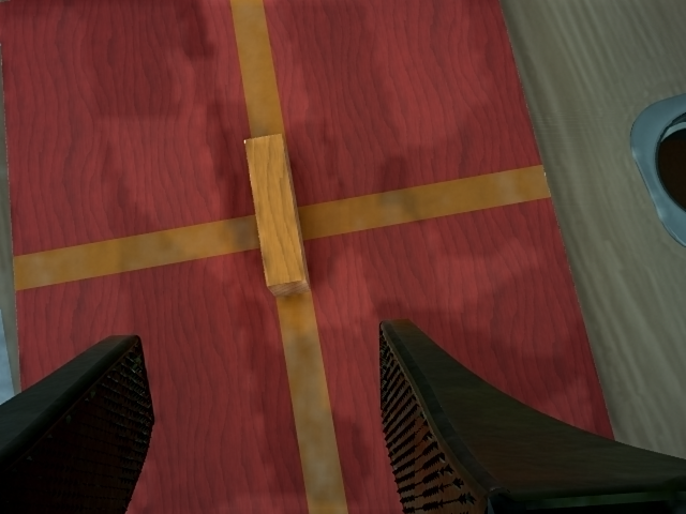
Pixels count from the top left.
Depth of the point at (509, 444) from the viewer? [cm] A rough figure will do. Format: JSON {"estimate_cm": 6}
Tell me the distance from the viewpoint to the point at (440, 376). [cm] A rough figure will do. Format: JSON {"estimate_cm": 9}
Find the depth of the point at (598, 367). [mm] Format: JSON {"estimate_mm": 250}
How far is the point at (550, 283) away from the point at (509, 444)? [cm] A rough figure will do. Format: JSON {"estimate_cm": 18}
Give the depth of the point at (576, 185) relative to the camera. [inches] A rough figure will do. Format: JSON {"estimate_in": 11}
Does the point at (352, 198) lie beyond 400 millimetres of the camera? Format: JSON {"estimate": false}
